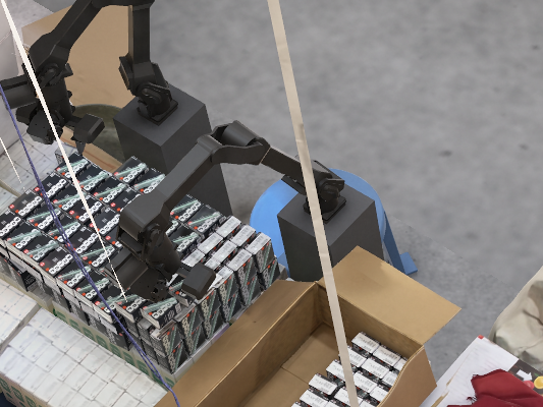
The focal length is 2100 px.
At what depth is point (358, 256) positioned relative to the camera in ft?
13.291

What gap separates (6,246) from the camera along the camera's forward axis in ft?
13.813

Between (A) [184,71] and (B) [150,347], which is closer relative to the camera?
(B) [150,347]

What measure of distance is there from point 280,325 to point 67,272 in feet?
1.449

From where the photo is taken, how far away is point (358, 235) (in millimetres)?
4209

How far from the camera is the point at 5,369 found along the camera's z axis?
13.631 feet

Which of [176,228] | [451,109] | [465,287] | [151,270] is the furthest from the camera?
[451,109]

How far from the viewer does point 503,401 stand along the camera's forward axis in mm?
3932

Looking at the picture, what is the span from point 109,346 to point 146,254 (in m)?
0.470

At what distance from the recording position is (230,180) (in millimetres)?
5506

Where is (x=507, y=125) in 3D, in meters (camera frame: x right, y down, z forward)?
(0.620, -0.205, 5.515)

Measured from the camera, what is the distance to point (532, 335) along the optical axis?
4241 mm

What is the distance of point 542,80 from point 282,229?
5.164ft

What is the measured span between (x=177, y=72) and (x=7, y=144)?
1306 millimetres

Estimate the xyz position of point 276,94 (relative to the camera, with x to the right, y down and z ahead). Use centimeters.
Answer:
(1.4, -29.5, 566.9)

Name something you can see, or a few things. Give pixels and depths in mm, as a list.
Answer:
- standing juice carton [264, 255]: 4107 mm
- boxed juice carton [387, 357]: 3967 mm

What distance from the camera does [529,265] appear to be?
17.186 feet

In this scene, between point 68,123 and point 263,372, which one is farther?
point 68,123
